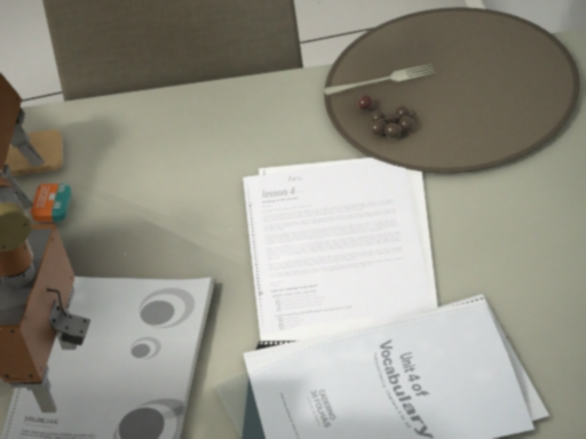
Question: Estimate the distance from the camera to the spot at pixel x=47, y=88.
Answer: roughly 4.14 m

Question: Given 2 m, is the round grey-brown tray near x=512, y=88 nearer the camera than that?
Answer: no

Question: Determine whether the translucent plastic sheet near x=236, y=393 or the metal fork near x=332, y=90 is closer to the camera.
Answer: the translucent plastic sheet

Question: What's the camera depth reading for the spot at pixel x=388, y=326?
Answer: roughly 2.54 m

Question: How far is the metal fork near x=332, y=90 to the translucent plastic sheet near x=236, y=393?
Answer: roughly 0.55 m

Question: how far away is the spot at pixel x=366, y=376 from the camera in this shot
Answer: roughly 2.48 m

Question: Which would the camera see as farther away: the spot at pixel x=211, y=41 or the spot at pixel x=484, y=328?
Answer: the spot at pixel x=211, y=41

Question: Depth estimate for the spot at pixel x=480, y=154, please.
Answer: roughly 2.75 m

